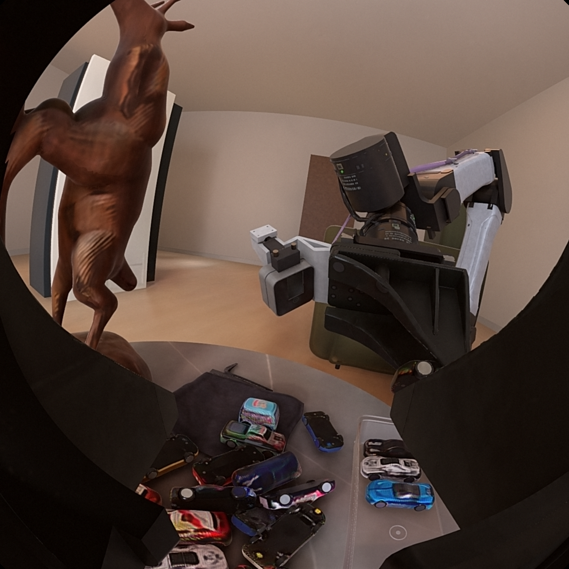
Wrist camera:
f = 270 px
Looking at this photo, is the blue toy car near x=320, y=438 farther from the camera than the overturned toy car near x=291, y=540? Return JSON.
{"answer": true}
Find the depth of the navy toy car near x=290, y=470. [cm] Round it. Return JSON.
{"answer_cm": 21}
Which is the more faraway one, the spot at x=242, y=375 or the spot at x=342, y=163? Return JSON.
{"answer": "spot at x=242, y=375"}
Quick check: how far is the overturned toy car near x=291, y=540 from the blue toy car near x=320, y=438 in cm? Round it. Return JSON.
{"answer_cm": 13}
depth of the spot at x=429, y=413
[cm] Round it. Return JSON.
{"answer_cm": 7}
